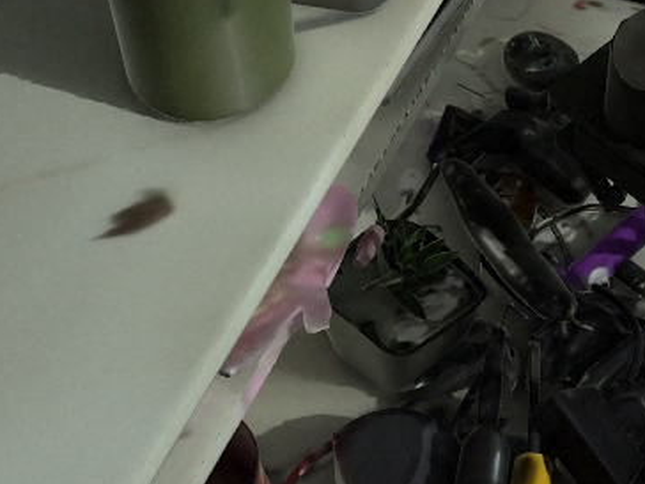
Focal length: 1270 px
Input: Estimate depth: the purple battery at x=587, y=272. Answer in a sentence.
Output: The camera sees the purple battery at x=587, y=272 at a depth of 27.5 inches.
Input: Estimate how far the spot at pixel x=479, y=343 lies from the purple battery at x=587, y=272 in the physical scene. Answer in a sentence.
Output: Going straight from the purple battery at x=587, y=272 to the spot at pixel x=479, y=343 covers 3.2 inches.
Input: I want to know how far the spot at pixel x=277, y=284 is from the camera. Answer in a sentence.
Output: Relative to the camera, the spot at pixel x=277, y=284 sits at a depth of 21.4 inches.
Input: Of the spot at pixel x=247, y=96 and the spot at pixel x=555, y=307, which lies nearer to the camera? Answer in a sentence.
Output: From the camera's viewpoint, the closer of the spot at pixel x=247, y=96 and the spot at pixel x=555, y=307 is the spot at pixel x=247, y=96.
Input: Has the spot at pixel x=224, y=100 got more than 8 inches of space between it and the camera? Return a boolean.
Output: True
